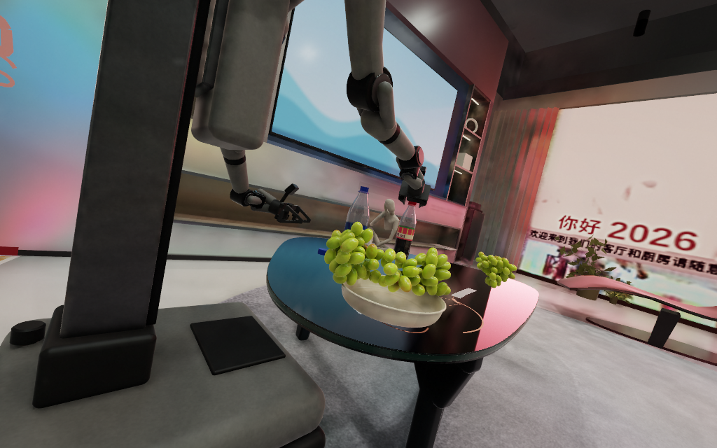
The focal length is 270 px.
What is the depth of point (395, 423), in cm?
73.3
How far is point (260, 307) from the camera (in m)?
1.243
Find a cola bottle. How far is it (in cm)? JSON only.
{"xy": [404, 242], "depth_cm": 102.3}
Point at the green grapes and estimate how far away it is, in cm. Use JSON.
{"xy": [344, 248], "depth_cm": 44.5}
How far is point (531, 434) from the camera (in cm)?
80.6
